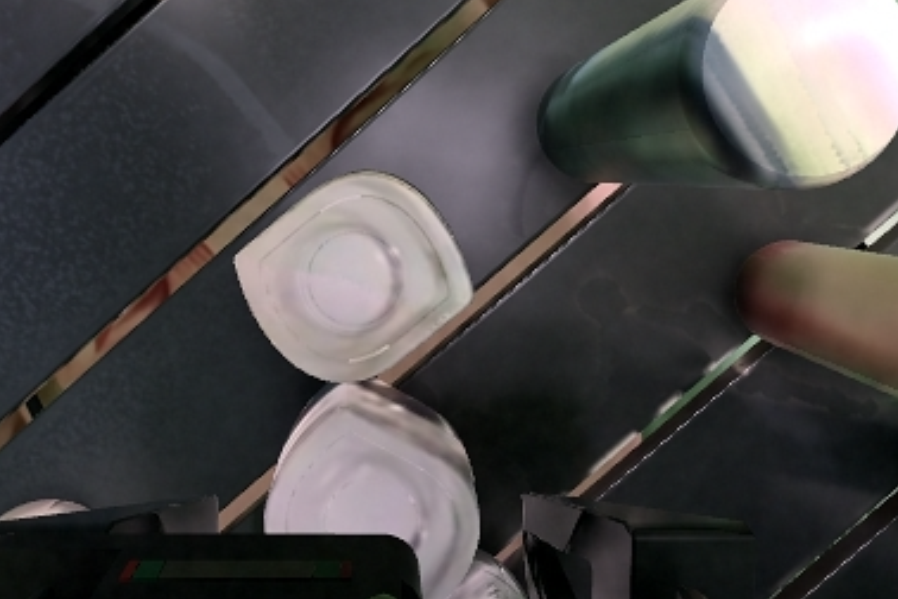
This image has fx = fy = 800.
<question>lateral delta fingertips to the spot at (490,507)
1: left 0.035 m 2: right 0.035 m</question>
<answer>2</answer>
